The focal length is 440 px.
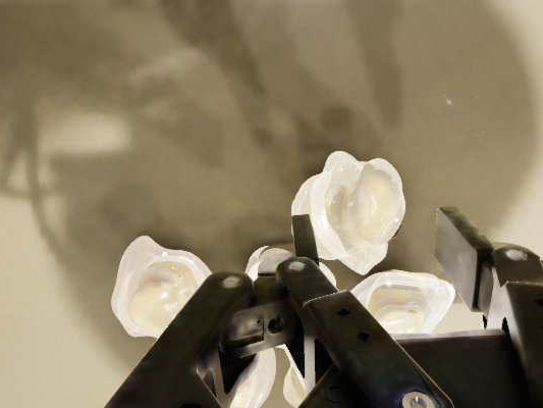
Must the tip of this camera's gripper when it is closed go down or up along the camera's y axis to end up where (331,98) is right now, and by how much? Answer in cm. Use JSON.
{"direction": "up", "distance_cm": 5.5}

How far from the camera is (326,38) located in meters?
0.170

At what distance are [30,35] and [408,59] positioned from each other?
0.147 meters

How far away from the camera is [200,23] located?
0.551 ft

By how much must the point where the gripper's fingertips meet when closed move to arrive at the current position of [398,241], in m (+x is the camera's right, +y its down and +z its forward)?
(0.021, 0.007, 0.035)

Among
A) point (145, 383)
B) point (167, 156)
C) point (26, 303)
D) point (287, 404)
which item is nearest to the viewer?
point (145, 383)

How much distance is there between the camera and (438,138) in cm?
18.7

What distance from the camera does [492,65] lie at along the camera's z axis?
0.175 meters

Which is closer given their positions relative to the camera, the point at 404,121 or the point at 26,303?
the point at 404,121

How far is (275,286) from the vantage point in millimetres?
126

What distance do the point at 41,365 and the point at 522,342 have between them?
23.5 cm

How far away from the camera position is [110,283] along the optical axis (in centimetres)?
21.4

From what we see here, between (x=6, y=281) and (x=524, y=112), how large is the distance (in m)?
0.248

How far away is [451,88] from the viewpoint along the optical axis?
0.178 m

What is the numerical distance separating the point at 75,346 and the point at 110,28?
159 millimetres

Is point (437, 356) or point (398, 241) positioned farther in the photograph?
point (398, 241)

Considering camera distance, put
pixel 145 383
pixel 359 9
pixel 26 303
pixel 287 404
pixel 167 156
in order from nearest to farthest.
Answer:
pixel 145 383 → pixel 359 9 → pixel 167 156 → pixel 26 303 → pixel 287 404

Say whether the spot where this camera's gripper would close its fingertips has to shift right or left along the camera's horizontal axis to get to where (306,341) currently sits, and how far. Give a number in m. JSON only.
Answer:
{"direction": "left", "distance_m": 0.031}

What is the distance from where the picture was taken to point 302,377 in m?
0.116

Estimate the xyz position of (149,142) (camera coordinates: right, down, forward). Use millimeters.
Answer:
(-52, -26, 186)

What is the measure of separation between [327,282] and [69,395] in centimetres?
19.8

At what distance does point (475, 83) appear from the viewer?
0.177 meters

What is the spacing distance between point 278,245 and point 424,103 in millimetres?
89

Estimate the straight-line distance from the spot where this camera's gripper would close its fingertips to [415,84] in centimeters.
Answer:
6.4

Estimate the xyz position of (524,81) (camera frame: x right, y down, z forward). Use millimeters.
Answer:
(104, -51, 177)

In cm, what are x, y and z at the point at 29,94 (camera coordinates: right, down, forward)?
(-9.7, -4.4, 17.8)

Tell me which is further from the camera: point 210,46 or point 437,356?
point 210,46
